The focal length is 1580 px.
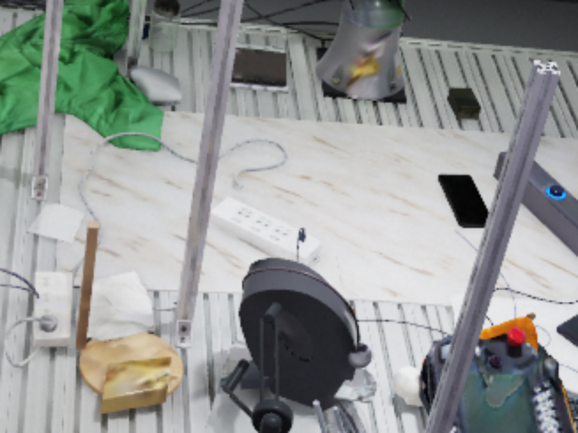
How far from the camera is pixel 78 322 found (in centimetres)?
263.6

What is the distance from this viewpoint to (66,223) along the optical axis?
295.1cm

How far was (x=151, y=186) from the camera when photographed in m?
3.096

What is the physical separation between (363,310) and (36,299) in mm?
597

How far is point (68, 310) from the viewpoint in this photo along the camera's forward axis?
2.728m

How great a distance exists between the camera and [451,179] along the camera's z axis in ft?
10.706

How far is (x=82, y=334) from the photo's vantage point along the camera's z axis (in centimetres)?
265.3

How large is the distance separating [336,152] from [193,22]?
580 mm

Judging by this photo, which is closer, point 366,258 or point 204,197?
point 204,197

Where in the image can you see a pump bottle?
[168, 36]

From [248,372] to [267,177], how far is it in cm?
61.8

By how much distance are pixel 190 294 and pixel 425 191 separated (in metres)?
0.701

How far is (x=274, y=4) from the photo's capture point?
534.4 cm

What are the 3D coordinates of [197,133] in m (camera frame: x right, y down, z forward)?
(-0.191, -0.172, 3.273)

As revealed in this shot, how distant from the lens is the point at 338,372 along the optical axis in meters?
2.608

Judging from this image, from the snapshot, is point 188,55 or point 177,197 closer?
point 177,197

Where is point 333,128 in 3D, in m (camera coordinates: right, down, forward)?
(0.094, -0.188, 3.370)

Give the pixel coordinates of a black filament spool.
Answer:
[271, 391]
